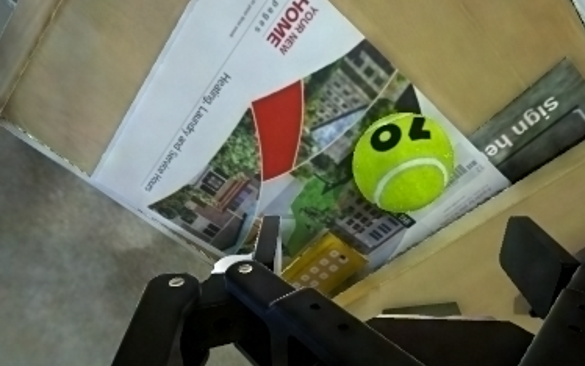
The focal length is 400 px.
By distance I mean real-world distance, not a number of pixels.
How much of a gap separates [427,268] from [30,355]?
0.335 metres

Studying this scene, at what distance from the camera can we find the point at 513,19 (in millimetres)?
263

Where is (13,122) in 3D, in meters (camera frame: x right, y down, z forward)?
(-0.211, -0.043, 0.321)

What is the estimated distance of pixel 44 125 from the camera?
1.053ft

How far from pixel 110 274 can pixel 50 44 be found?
9.17 inches

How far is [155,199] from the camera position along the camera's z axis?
0.347 meters

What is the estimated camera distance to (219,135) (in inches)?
12.32

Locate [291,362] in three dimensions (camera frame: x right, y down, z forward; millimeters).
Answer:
(0, 43, 92)

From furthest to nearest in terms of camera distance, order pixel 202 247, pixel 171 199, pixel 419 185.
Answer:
1. pixel 202 247
2. pixel 171 199
3. pixel 419 185

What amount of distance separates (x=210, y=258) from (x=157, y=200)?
76mm

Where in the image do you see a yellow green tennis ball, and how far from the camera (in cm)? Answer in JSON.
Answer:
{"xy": [418, 146], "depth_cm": 24.5}

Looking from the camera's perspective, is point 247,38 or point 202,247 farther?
point 202,247

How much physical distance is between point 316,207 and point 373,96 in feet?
0.334

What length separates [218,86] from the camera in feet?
0.965

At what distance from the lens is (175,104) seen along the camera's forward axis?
0.992ft

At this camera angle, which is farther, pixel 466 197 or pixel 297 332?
pixel 466 197

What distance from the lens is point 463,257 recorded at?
1.053 ft

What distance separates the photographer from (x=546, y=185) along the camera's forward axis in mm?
283
